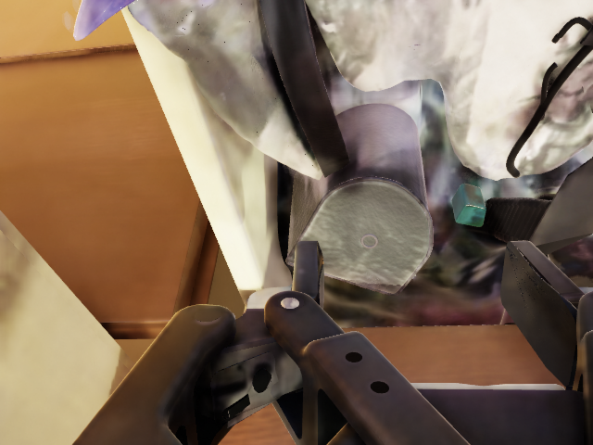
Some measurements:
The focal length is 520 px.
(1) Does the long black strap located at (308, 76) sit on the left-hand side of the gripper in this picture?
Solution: Yes.
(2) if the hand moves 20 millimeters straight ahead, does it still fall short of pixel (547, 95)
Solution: Yes.
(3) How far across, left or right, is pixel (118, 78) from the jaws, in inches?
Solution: Something like 6.4 inches to the left.
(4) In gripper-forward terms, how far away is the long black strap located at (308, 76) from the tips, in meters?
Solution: About 0.016 meters, forward only.
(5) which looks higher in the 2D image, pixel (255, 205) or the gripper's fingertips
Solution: Pixel (255, 205) is higher in the 2D image.
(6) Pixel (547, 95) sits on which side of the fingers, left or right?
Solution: Right, no doubt.
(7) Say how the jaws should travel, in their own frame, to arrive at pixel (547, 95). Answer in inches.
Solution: Using the gripper's own axes, the move from the fingertips to pixel (547, 95) is 2.4 inches to the right, 1.8 inches up and 2.2 inches forward.
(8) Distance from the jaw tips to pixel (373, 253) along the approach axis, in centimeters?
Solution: I'd say 4.6 centimeters.
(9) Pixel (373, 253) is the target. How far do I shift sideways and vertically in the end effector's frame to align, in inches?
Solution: It's 0.2 inches to the left and 0.7 inches down in the gripper's frame.
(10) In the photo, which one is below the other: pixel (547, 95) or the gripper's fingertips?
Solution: In the photo, the gripper's fingertips are below pixel (547, 95).
